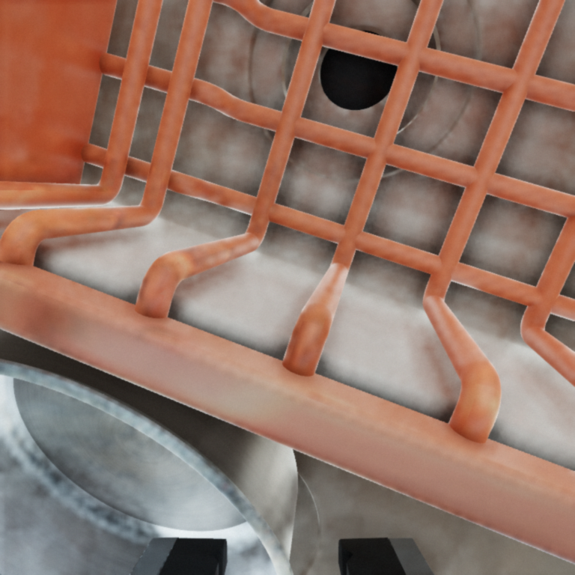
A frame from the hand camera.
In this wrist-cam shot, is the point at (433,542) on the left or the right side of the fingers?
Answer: Right
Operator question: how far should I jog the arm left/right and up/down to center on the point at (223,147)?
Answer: Left 0.016 m; up 0.098 m
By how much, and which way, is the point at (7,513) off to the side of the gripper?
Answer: Left 0.080 m
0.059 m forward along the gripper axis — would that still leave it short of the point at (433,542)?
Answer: No
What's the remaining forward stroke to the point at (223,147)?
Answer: About 0.015 m
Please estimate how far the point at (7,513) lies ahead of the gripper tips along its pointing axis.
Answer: About 0.032 m
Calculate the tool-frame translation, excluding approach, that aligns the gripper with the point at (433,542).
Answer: Right 0.042 m; down 0.011 m
